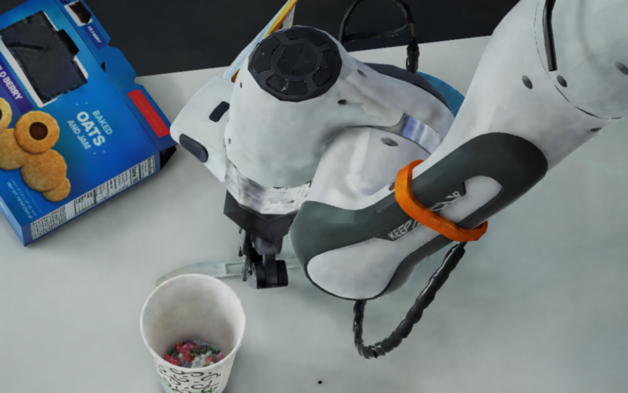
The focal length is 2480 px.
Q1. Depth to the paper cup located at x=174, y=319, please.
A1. 214 centimeters, roughly.

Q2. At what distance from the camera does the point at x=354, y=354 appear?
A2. I'd say 219 centimeters.

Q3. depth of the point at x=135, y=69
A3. The camera is 260 centimeters from the point at x=135, y=69.

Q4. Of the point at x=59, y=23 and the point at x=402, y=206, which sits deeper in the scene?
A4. I'd go with the point at x=59, y=23.

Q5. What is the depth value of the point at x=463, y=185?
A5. Roughly 178 centimeters.

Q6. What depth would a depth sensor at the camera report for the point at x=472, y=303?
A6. It's about 221 centimeters away.

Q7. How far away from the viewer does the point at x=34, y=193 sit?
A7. It's 220 centimeters away.

